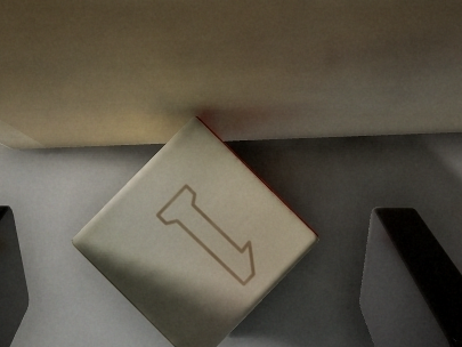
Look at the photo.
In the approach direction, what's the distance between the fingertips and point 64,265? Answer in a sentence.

Looking down the gripper's axis, the fingertips are behind point 64,265 by 1.2 cm.

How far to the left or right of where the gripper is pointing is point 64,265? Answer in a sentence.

The TCP must translate sideways to align with point 64,265, by 2.9 cm left.

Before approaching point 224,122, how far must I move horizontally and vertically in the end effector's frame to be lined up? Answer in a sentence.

To line the gripper up with point 224,122 in its own frame, it should move 0.6 cm right and 2.1 cm up.

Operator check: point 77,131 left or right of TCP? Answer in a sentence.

Point 77,131 is positioned to the gripper's left.

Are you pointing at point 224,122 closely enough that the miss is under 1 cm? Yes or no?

no

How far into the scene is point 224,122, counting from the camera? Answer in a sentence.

Measured from the camera, point 224,122 is 10.4 cm away.

